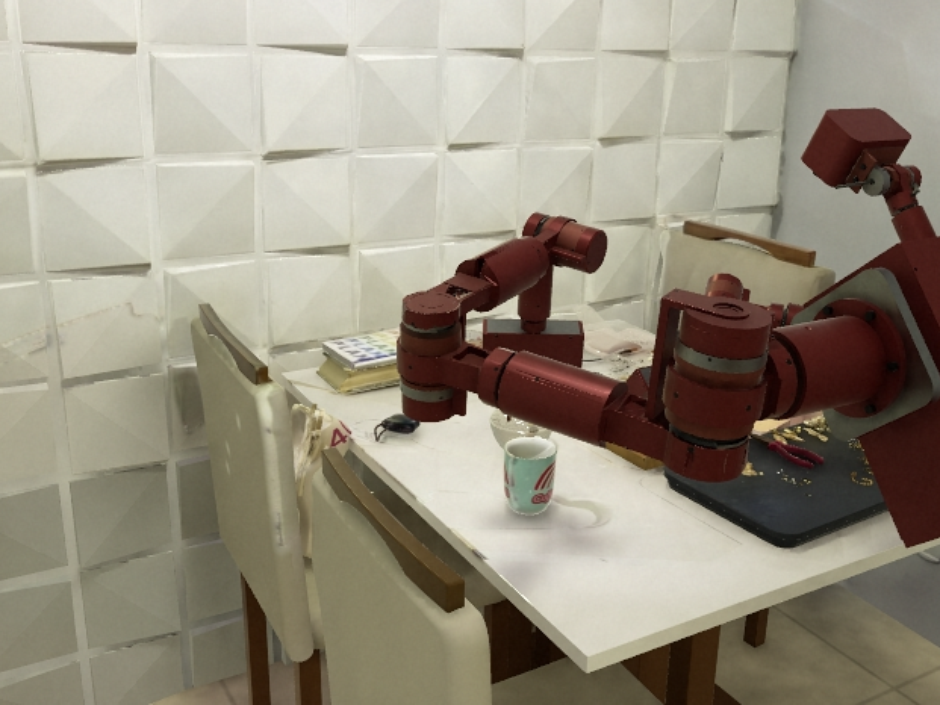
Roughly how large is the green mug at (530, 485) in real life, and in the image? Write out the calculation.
Actual span: about 12.4 cm
Edge pixels: (530, 437), (530, 513)
Span in the image = 513 - 437 = 76 px
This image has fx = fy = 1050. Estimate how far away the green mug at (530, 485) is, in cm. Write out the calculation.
Distance = focal length * actual span / span in the image = 1050 * 12.4 / 76 = 171.3 cm
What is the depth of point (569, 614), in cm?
139.7
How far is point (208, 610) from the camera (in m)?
2.34
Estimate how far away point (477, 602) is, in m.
2.01
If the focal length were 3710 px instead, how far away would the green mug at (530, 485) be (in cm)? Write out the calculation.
Distance = focal length * actual span / span in the image = 3710 * 12.4 / 76 = 605.3 cm
